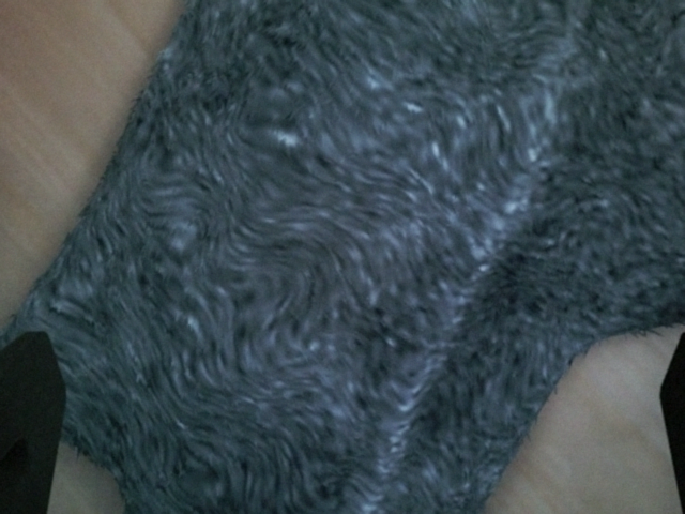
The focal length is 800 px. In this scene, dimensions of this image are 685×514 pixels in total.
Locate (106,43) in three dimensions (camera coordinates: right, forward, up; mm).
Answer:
(-46, 157, 42)

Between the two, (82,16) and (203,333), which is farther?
(82,16)

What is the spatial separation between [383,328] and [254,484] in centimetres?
3.6

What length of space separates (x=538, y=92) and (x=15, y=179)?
10.1cm

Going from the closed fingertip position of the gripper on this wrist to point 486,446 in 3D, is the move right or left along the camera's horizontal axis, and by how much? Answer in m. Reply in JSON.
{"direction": "right", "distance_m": 0.024}

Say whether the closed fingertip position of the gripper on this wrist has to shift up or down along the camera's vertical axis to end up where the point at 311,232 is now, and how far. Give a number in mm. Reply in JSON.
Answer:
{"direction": "up", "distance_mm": 19}

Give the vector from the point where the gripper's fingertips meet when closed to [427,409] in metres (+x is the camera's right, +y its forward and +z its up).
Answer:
(0.012, 0.026, -0.012)

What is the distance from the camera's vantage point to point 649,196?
140mm

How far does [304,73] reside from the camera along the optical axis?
0.419 feet

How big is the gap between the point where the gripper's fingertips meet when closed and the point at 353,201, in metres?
0.03

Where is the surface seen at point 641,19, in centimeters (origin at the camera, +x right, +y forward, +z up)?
(5.2, 14.0, 4.2)

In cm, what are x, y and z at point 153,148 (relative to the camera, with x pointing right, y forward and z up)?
(-3.5, 14.6, 2.0)

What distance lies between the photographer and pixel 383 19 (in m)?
0.12

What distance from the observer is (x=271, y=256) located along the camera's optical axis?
0.13 metres

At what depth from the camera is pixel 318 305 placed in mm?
131

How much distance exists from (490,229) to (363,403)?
1.45 inches

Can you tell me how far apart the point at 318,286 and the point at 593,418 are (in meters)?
0.07

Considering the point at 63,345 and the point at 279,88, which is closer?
the point at 279,88

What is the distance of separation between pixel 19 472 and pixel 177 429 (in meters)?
0.04

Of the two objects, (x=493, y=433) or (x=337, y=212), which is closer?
(x=337, y=212)

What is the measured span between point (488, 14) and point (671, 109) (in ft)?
0.13

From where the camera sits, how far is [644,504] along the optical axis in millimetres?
157

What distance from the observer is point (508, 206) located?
13.3cm

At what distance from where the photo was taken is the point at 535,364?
151mm

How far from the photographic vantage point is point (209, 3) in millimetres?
148
